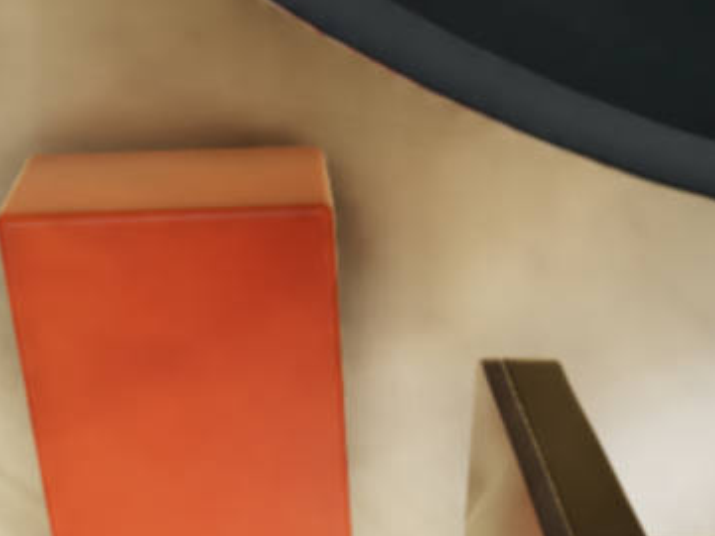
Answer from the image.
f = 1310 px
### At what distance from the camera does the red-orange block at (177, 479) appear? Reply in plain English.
That's 4.7 inches.

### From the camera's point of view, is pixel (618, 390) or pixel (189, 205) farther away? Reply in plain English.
pixel (618, 390)

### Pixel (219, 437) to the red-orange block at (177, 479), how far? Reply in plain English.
Roughly 0.2 inches in a straight line.

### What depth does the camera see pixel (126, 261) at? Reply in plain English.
Somewhere near 4.4 inches.

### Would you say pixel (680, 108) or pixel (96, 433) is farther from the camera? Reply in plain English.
Pixel (96, 433), I'd say.

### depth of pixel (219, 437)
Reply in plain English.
It's about 4.6 inches away.

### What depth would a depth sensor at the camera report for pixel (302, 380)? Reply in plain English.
It's 4.6 inches away.

